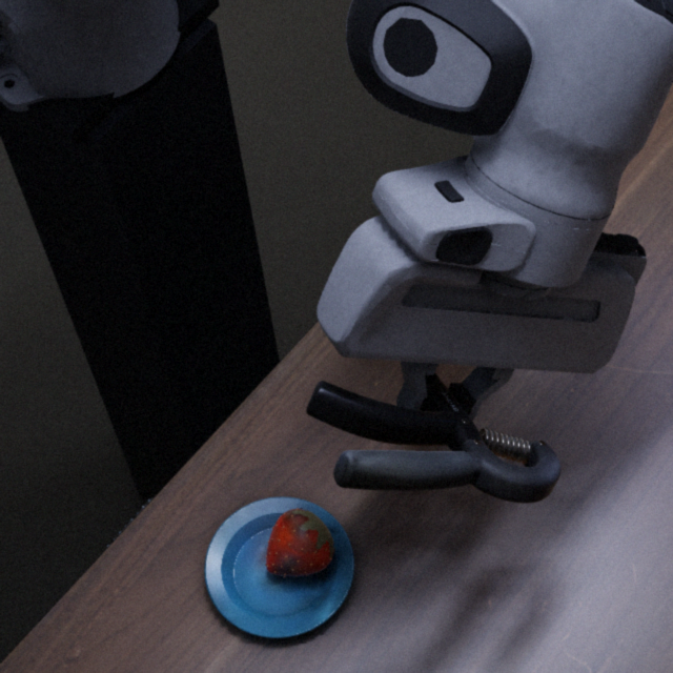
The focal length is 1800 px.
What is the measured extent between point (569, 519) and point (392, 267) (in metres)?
0.295

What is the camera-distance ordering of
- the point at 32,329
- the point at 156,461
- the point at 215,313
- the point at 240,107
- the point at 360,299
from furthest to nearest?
the point at 240,107, the point at 32,329, the point at 156,461, the point at 215,313, the point at 360,299

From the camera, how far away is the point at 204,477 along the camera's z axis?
48.56 inches

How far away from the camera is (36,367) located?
228.1 centimetres

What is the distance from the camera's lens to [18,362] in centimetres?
228.6

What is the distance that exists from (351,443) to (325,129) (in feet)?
4.077

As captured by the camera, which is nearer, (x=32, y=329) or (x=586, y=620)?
(x=586, y=620)

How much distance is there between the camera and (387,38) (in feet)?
3.215

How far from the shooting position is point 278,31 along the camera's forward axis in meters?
2.516

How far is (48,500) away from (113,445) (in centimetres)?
10.3

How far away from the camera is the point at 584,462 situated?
1.222 m

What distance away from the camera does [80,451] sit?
2220 millimetres

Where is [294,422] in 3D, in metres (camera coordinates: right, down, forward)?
(-0.029, 0.060, 1.250)

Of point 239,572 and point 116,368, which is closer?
point 239,572

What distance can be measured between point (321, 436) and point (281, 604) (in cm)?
12.5

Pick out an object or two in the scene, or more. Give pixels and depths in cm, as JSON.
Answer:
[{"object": "hand grip exerciser", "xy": [410, 471], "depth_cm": 101.0}, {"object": "red strawberry", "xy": [288, 551], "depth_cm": 116.5}]

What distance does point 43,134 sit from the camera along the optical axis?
4.751 ft

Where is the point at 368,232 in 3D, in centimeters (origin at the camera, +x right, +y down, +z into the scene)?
(1.8, -5.8, 101.4)
